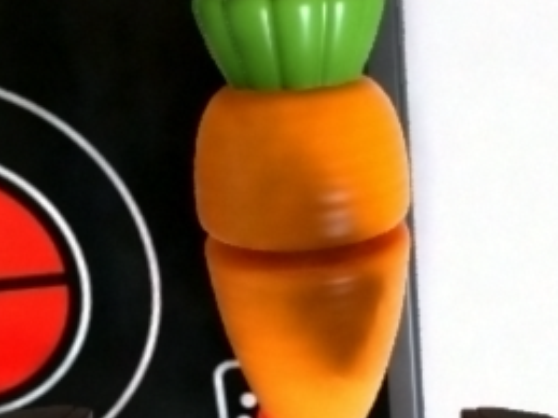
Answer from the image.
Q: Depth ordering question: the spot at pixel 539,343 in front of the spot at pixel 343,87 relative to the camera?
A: nope
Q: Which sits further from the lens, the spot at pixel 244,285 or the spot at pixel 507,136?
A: the spot at pixel 507,136
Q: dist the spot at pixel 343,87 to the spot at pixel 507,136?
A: 52 millimeters
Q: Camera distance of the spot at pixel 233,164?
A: 108 millimeters
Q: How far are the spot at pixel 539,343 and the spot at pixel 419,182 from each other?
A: 47 millimeters
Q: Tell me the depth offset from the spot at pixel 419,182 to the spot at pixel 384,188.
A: -37 millimeters
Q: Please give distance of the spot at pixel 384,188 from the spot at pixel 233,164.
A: 24 millimeters
